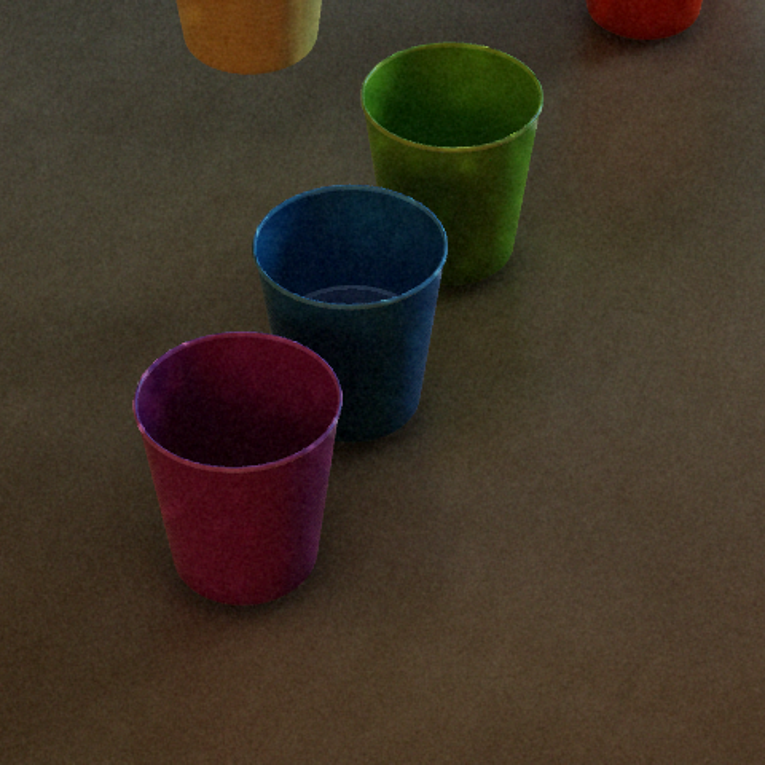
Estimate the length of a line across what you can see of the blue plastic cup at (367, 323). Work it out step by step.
Actual size ≈ 10.1 cm
Endpoints: (334, 185), (393, 431)
Size in the image = √((393 − 334)² + (431 − 185)²) = 253 px
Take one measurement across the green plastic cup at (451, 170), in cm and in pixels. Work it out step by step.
Actual size ≈ 10.2 cm
Endpoints: (451, 43), (451, 285)
Size in the image = 285 − 43 = 242 px
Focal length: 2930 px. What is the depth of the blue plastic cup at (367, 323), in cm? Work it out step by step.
Distance = focal length × actual size / size in the image = 2930 × 10.1 / 253 = 117.0 cm
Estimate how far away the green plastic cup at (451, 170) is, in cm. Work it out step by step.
Distance = focal length × actual size / size in the image = 2930 × 10.2 / 242 = 123.5 cm
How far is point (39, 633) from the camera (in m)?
1.085
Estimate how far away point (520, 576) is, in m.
1.115
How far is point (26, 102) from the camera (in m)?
1.334
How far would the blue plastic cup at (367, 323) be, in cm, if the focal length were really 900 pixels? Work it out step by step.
Distance = focal length × actual size / size in the image = 900 × 10.1 / 253 = 35.9 cm
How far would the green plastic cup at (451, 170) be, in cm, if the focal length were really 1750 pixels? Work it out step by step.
Distance = focal length × actual size / size in the image = 1750 × 10.2 / 242 = 73.8 cm
